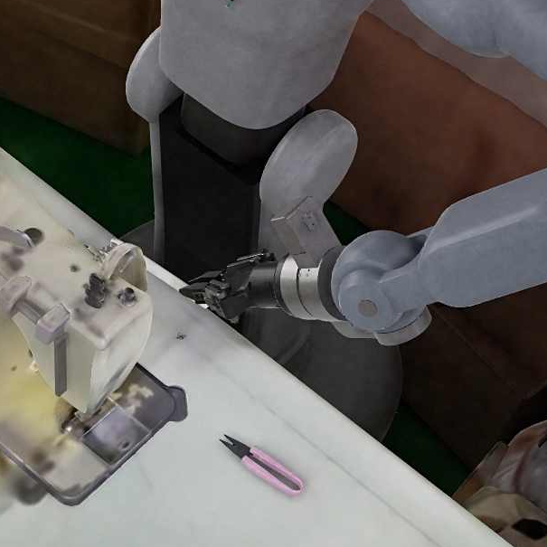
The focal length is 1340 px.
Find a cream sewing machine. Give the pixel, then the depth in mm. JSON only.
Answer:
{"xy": [64, 317], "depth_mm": 1273}

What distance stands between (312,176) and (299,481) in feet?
1.157

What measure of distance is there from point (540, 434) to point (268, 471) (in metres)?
0.714

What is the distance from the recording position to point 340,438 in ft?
4.942

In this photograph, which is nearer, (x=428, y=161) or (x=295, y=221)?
(x=295, y=221)

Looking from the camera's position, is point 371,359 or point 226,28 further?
point 371,359

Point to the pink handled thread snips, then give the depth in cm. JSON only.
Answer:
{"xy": [263, 474], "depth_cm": 145.0}

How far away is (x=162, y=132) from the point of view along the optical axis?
165.1 centimetres

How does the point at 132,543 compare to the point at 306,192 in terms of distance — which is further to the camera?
the point at 306,192

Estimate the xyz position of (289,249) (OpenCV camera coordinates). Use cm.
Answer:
(1.6, -2.3, 132.0)

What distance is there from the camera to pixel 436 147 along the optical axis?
2.435 meters

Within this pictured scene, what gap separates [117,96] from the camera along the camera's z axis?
102.18 inches

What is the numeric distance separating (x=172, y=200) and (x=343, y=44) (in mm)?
374

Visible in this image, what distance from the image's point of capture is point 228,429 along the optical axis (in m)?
1.488

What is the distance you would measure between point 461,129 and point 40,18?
0.822 metres

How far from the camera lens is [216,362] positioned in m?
1.540

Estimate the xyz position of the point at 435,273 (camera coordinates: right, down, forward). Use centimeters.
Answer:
(14.6, 0.0, 120.5)

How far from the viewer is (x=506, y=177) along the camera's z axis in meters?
2.369

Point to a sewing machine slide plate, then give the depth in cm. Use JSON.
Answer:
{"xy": [120, 425], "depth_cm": 146.5}

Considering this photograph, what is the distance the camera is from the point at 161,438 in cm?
146.5
